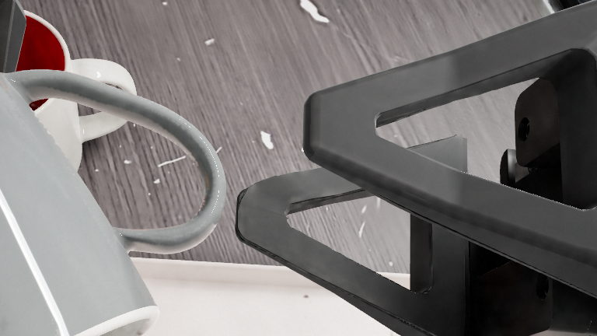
Depth comparison of the spot at pixel (150, 25) and the spot at pixel (227, 231): the farther is the spot at pixel (150, 25).
From the lens, the spot at pixel (488, 120) is about 60.5 cm away.
The front-to-back separation from the spot at pixel (559, 238) back to the spot at pixel (291, 303) is 31.4 cm.
Measured in 3D, the distance from the spot at pixel (559, 238) to the spot at pixel (227, 231) is 35.5 cm.
In this image, the depth of the spot at pixel (291, 218) is roughly 55.3 cm.
